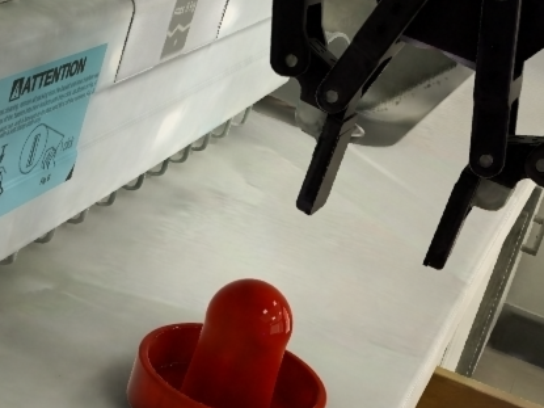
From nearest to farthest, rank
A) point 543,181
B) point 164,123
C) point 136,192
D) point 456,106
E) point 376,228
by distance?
point 543,181
point 164,123
point 136,192
point 376,228
point 456,106

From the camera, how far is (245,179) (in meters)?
0.771

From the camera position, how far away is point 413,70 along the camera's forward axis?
1.616m

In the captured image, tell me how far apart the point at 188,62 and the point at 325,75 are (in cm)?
18.1

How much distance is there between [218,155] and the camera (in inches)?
31.45

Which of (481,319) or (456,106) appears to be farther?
(481,319)

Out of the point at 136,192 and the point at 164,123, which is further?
the point at 136,192

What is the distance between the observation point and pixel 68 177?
52.2cm

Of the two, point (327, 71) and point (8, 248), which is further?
point (8, 248)

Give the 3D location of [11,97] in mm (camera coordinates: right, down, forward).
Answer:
(-89, -36, 437)

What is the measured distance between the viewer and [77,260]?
59.2cm

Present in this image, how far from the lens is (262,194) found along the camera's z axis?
2.472ft

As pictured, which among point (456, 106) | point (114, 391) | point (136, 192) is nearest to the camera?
point (114, 391)

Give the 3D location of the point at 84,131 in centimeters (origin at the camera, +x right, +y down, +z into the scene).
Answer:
(-7.6, -2.9, 52.4)

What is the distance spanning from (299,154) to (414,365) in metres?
0.285

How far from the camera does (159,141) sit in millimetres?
625

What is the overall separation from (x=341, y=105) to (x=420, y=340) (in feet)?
0.667

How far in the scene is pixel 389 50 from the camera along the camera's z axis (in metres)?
0.443

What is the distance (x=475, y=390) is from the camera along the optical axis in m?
0.764

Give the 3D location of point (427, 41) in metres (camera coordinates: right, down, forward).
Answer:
(0.053, -0.055, 0.438)

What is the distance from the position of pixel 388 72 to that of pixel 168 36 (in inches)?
42.29

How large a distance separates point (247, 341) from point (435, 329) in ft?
0.637

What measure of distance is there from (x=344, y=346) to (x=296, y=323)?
0.025 m
